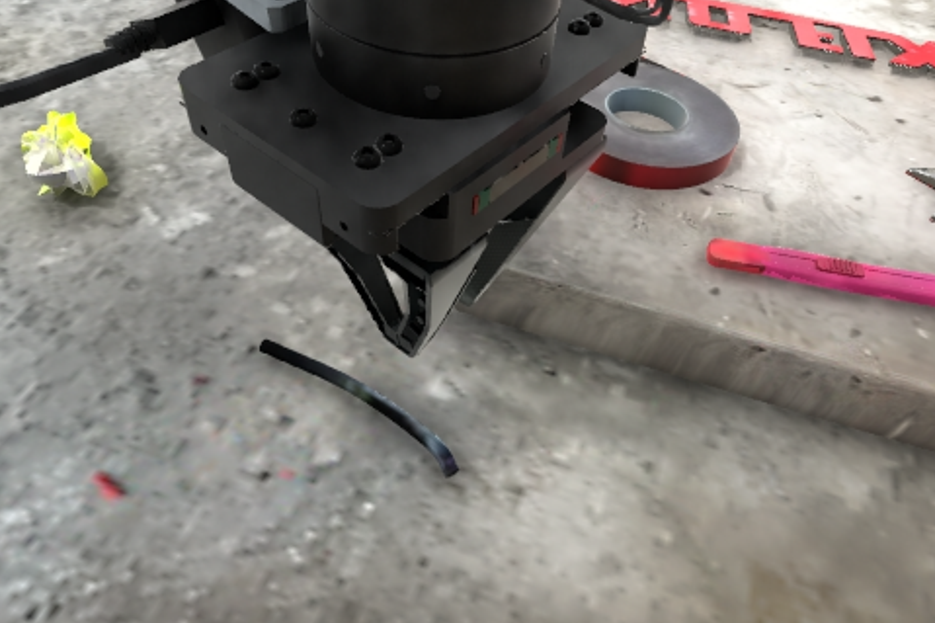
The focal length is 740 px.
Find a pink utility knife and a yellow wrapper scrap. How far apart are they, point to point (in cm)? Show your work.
Pink utility knife: pixel (791, 262), depth ~ 31.1 cm
Yellow wrapper scrap: pixel (49, 165), depth ~ 35.6 cm
Gap in the image plane ~ 34.2 cm
Depth gap = 35.6 - 31.1 = 4.5 cm
Straight-line distance = sqrt(gap in the image plane**2 + depth gap**2) = sqrt(34.2**2 + 4.5**2) = 34.5 cm
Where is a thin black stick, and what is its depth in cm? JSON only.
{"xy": [303, 364], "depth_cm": 30.6}
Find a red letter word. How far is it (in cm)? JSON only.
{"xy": [906, 55], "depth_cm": 43.2}
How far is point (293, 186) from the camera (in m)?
0.15
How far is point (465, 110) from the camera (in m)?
0.16
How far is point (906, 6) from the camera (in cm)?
58.0
